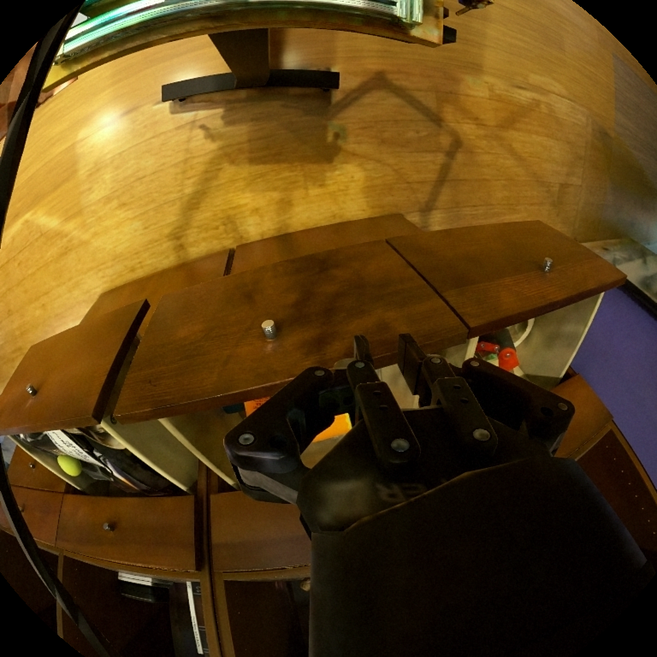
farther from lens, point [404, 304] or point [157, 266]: point [157, 266]
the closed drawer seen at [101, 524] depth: 11.4 inches
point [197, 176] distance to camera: 34.4 inches
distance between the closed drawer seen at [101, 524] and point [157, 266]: 40.8 inches
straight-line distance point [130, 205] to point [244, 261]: 22.2 inches
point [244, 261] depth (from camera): 37.1 inches
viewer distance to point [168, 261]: 41.4 inches
